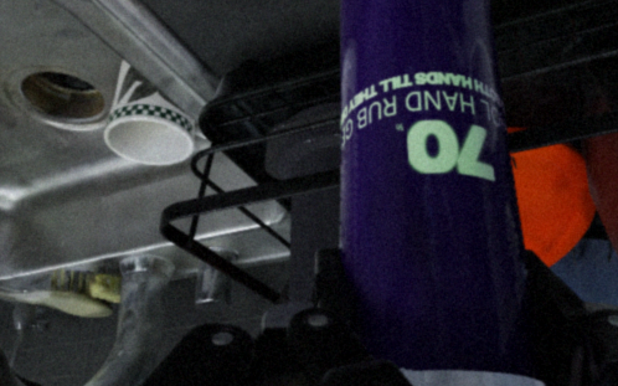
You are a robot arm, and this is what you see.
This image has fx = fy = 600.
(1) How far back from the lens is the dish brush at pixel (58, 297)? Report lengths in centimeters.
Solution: 73.3 cm.
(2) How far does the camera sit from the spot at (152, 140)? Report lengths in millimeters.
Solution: 600 mm.
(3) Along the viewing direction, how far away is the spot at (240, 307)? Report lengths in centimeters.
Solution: 79.4 cm.
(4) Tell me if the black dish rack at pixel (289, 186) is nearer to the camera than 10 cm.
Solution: No.
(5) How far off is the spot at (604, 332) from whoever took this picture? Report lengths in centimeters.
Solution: 11.5 cm.
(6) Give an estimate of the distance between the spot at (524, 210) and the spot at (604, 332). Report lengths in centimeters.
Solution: 32.0 cm.
